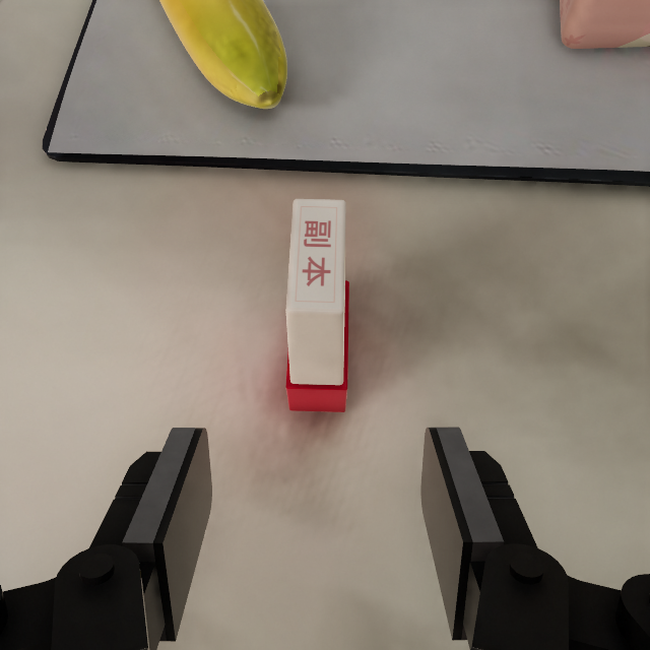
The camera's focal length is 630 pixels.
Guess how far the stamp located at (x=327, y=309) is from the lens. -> About 145mm.
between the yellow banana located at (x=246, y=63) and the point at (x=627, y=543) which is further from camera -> The yellow banana located at (x=246, y=63).
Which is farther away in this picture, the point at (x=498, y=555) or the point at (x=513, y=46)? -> The point at (x=513, y=46).
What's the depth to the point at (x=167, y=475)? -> About 118mm.
